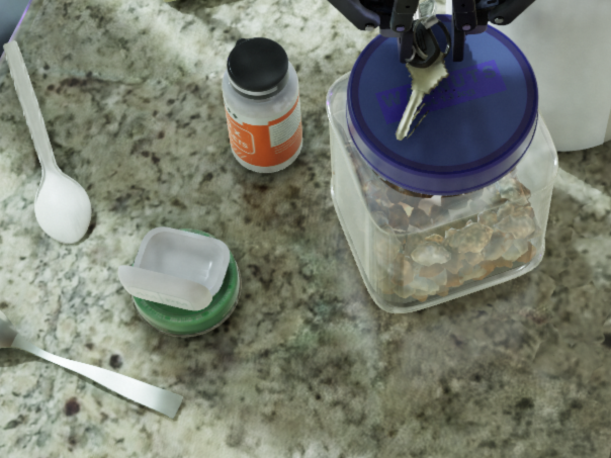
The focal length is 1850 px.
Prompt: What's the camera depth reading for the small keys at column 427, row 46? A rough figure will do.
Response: 108 centimetres

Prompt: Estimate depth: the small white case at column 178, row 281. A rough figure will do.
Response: 116 centimetres

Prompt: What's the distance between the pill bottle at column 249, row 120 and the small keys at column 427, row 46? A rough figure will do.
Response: 17 centimetres

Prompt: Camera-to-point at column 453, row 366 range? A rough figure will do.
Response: 120 centimetres

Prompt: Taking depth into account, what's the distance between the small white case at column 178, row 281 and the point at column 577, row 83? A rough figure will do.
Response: 29 centimetres

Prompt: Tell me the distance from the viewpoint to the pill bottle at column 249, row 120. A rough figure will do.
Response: 121 centimetres

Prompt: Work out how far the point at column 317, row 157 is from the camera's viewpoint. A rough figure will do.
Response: 128 centimetres

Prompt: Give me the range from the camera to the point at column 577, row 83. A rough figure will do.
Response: 119 centimetres

